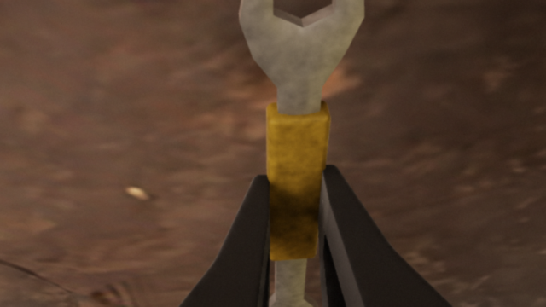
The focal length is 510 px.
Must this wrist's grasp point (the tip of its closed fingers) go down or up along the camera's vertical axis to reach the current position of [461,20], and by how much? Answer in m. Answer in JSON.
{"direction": "up", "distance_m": 0.080}

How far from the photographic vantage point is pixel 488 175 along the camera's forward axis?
365 millimetres

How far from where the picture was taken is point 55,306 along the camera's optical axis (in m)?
0.499

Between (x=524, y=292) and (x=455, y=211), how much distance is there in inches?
5.99

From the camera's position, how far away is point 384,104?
12.59 inches

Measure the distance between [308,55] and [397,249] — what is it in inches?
14.55

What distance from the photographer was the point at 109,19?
0.279m

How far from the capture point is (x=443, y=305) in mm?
67

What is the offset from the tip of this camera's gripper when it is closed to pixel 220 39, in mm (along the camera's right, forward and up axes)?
(-34, 171, 72)

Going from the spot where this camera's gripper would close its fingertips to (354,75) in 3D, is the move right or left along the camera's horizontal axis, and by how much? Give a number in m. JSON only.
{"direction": "right", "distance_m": 0.043}

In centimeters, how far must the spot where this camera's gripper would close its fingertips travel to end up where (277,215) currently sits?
0.7

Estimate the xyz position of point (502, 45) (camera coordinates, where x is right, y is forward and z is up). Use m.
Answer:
(0.130, 0.289, 0.061)

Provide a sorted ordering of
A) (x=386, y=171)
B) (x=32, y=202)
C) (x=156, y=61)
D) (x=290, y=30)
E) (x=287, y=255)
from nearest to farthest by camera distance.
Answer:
(x=290, y=30), (x=287, y=255), (x=156, y=61), (x=386, y=171), (x=32, y=202)

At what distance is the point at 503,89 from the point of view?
31.1 cm

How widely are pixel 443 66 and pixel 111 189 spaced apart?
245 mm

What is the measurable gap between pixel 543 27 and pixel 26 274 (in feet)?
1.461

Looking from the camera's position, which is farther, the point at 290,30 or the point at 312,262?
the point at 312,262

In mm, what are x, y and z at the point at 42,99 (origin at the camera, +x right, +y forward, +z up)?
(-143, 318, 34)

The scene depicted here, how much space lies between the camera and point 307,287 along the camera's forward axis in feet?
1.553

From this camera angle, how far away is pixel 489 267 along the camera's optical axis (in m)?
0.449

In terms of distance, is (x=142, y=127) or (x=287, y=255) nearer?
(x=287, y=255)

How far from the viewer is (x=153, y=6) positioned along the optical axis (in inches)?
10.75

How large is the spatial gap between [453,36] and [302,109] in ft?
0.719

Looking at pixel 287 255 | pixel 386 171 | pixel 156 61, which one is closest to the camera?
pixel 287 255

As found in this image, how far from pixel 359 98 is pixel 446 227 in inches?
6.13

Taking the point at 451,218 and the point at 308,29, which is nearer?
the point at 308,29

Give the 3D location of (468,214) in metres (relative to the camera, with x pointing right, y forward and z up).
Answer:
(0.152, 0.397, -0.047)
